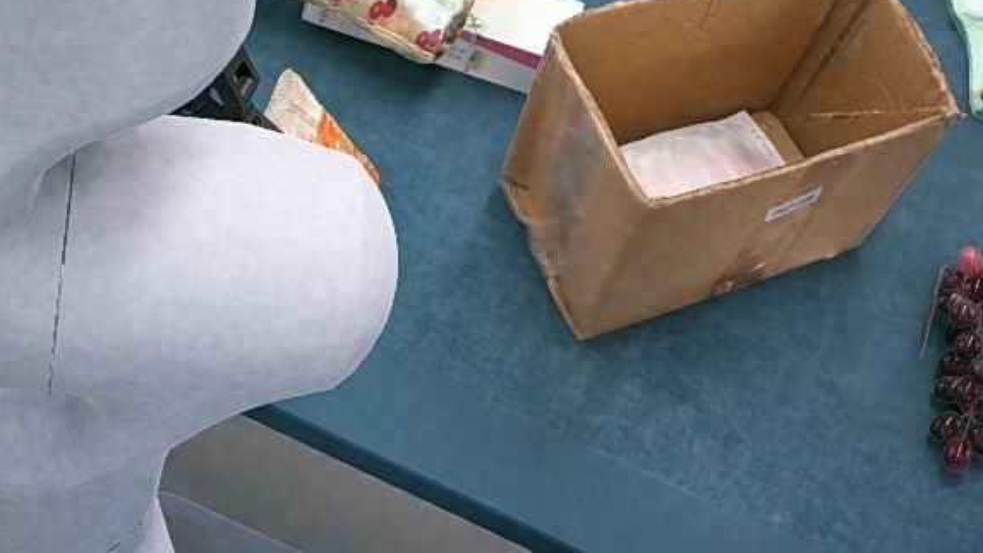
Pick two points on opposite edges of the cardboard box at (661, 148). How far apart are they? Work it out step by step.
Real size ≈ 29.3 cm
Endpoints: (506, 202), (934, 56)
Apparent size = √((934 - 506)² + (202 - 56)²) = 452 px
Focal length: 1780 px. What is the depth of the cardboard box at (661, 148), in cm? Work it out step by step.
Distance = focal length × real size / apparent size = 1780 × 29.3 / 452 = 115.4 cm
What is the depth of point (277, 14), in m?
1.21
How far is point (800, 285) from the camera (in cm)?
119.4
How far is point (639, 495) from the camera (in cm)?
107.3
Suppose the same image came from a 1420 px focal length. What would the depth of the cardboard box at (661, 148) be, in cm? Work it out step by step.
Distance = focal length × real size / apparent size = 1420 × 29.3 / 452 = 92.0 cm
